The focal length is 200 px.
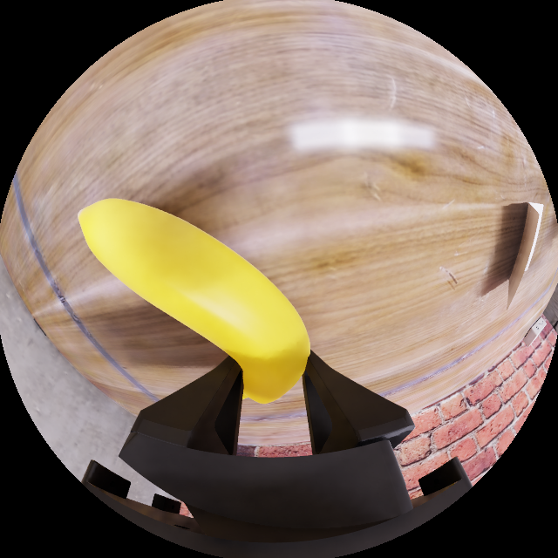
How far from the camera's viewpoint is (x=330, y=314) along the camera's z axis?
13.0 centimetres

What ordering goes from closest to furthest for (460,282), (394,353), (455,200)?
(455,200), (460,282), (394,353)

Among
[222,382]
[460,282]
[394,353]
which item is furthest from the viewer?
[394,353]

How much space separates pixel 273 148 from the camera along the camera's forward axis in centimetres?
7.6

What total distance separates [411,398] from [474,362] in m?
0.169

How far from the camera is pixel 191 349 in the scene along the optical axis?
14.9 centimetres

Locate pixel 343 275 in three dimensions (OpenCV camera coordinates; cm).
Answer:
(3.8, -0.2, 11.4)

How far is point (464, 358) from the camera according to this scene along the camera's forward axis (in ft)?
0.691

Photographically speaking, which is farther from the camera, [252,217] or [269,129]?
[252,217]

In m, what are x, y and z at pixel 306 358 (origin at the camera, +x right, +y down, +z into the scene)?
(0.014, 0.039, 0.090)

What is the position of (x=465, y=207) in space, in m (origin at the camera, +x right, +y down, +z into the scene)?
(0.131, -0.050, 0.086)

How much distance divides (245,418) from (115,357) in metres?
0.208

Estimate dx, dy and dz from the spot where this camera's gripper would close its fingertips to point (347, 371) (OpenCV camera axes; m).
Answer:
(0.073, 0.048, 0.062)

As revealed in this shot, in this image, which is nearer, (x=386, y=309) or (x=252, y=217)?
(x=252, y=217)

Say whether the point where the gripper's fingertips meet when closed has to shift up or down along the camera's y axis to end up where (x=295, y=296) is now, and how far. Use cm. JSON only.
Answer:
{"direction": "up", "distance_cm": 3.5}

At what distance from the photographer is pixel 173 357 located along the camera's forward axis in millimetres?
156

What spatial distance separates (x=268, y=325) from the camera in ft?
0.226

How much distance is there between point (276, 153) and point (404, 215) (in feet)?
0.257

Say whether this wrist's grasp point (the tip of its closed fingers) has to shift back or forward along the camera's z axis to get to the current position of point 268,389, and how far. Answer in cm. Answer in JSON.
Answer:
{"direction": "back", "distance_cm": 2.3}

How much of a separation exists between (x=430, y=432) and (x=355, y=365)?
0.451 metres

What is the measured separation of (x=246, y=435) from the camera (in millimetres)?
319

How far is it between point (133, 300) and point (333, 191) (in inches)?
6.02

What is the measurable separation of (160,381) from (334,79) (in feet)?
1.013

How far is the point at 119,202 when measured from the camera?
0.176 feet

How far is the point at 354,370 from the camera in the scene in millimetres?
174

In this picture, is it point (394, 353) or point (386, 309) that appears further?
point (394, 353)

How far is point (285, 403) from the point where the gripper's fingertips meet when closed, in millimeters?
148
